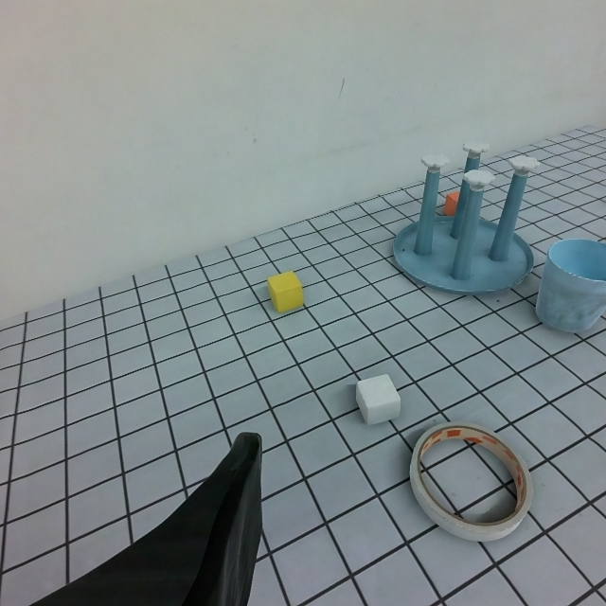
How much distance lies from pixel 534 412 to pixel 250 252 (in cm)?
41.9

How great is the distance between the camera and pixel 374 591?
28.1 centimetres

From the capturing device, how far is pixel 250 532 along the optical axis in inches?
3.58

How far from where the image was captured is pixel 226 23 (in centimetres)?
47.1

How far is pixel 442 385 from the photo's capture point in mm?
404

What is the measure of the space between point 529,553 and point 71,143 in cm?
59.2

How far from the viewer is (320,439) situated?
1.213 feet

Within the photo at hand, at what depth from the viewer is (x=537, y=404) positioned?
1.250 ft

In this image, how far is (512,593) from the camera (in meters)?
0.274

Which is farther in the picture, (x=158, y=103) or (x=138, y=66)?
(x=158, y=103)

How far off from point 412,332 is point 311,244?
0.228 meters

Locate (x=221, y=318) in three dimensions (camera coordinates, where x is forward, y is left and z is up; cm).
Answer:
(50.5, 10.2, -2.0)

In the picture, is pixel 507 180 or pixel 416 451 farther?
pixel 507 180

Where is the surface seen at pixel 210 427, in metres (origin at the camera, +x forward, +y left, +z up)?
(0.388, 0.089, -0.120)

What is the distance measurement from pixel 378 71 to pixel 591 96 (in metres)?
0.559

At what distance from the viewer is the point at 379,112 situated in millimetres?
631

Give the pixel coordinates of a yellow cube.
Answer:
(285, 286)

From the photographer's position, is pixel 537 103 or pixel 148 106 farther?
pixel 537 103

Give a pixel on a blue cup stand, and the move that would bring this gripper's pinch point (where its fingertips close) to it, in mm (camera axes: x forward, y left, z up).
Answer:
(489, 257), offset (439, -213, 106)

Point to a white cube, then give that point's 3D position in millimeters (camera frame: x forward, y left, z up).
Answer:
[373,399], at (364, -64, -87)
